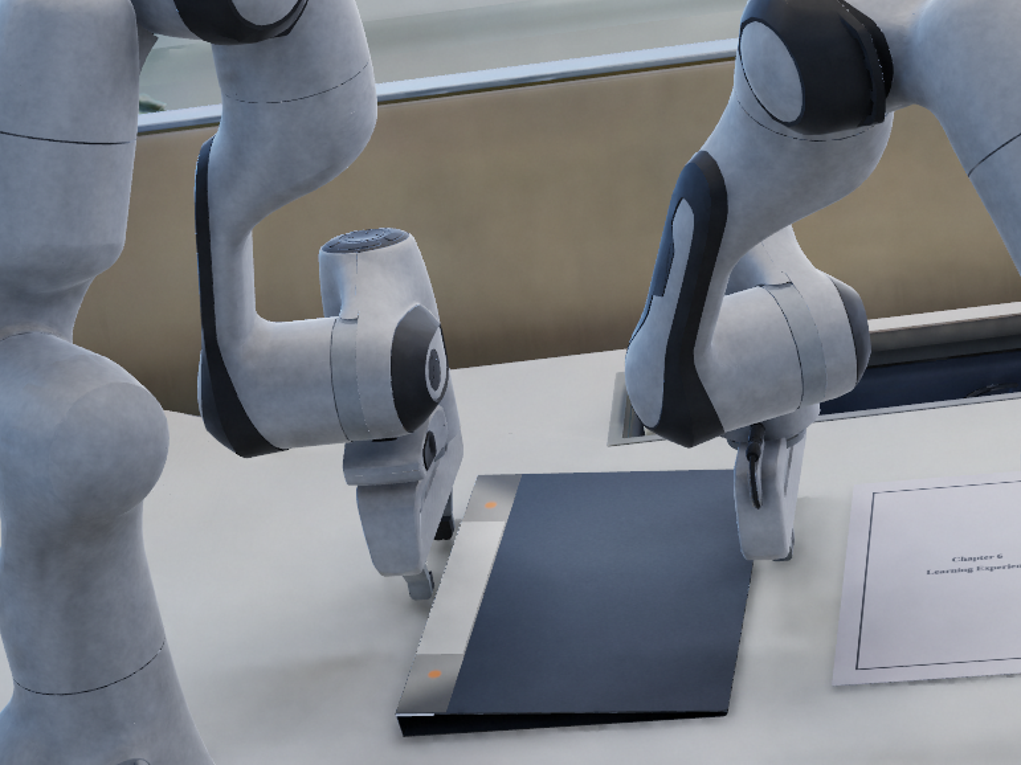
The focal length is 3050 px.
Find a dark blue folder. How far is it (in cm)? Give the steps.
Position in the image: (554, 610)
Edges: (431, 605), (746, 598)
Apparent size = sqrt((746 - 431)**2 + (605 - 598)**2) = 315 px
Actual size ~ 24.8 cm
Depth = focal length * actual size / apparent size = 3050 * 24.8 / 315 = 240.1 cm
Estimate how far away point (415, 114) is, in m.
2.75
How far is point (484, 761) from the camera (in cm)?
221.7
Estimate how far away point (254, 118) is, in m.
2.15
